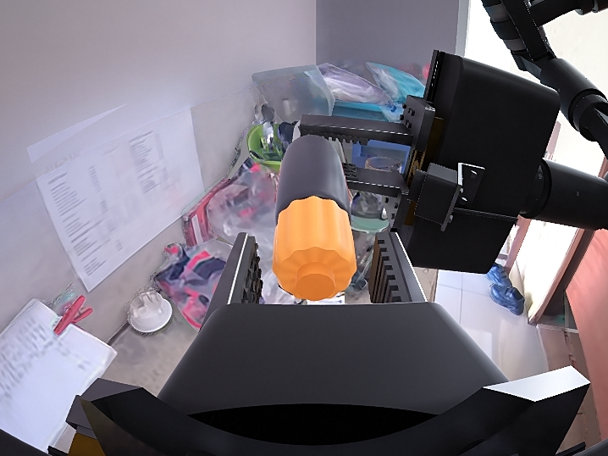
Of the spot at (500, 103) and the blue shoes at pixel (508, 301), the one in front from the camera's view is the spot at (500, 103).
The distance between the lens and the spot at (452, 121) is 155 mm.
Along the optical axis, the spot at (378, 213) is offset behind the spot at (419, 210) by 309 mm.
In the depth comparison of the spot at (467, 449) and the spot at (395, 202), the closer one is the spot at (467, 449).
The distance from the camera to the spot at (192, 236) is 573 mm.
